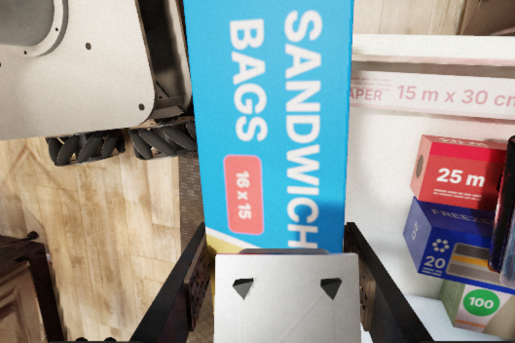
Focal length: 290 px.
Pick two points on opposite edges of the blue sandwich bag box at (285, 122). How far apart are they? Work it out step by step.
Real size ≈ 6.3 cm
Opposite edges: (196, 131), (349, 116)
Size in the image = sqrt((349 - 196)^2 + (131 - 116)^2) = 154 px
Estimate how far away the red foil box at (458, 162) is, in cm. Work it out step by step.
Real size ≈ 7.2 cm
Opposite edges: (452, 205), (462, 139)
Size in the image = sqrt((462 - 452)^2 + (205 - 139)^2) = 67 px
Distance = focal length * real size / size in the image = 290 * 7.2 / 67 = 31.2 cm
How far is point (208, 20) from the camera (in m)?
0.11
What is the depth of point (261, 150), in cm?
12.0
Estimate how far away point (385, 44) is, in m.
0.23
